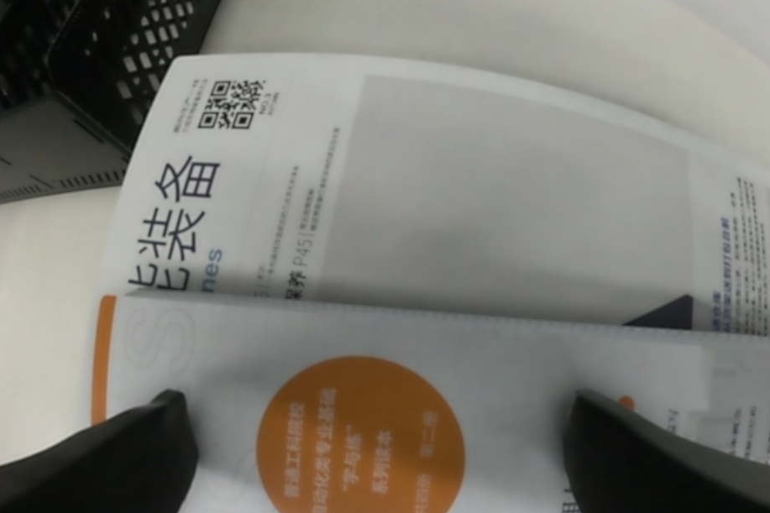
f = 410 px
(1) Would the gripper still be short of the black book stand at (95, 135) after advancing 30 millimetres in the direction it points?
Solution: yes
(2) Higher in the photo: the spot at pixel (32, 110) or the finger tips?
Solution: the spot at pixel (32, 110)
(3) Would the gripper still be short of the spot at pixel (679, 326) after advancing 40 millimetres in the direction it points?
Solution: no
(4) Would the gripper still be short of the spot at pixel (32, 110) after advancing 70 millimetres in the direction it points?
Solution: no
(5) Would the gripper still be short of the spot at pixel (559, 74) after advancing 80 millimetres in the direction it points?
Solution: yes
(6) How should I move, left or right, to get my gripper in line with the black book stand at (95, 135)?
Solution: left
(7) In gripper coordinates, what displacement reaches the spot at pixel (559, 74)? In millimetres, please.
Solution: right: 101 millimetres, up: 121 millimetres, forward: 146 millimetres
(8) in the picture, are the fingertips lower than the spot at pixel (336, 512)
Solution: no
